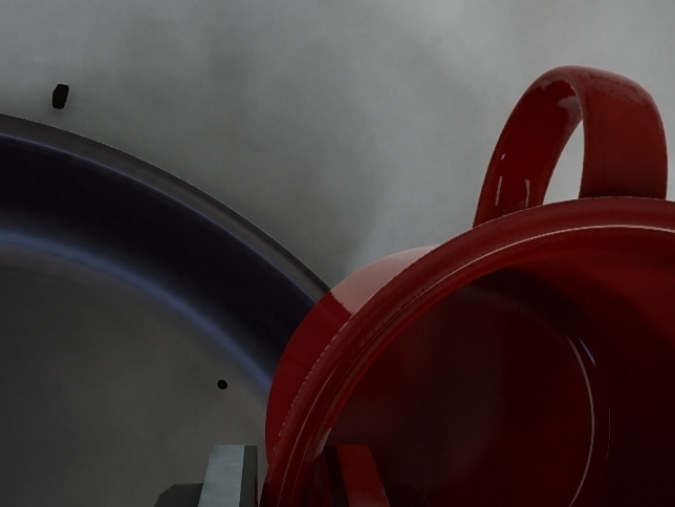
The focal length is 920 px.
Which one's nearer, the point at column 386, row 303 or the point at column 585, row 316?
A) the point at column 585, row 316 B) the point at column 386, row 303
B)

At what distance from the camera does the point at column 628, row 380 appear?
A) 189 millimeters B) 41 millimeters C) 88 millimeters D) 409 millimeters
A)

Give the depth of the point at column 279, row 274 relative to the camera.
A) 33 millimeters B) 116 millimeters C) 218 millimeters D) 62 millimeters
C)

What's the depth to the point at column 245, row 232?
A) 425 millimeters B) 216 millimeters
B)

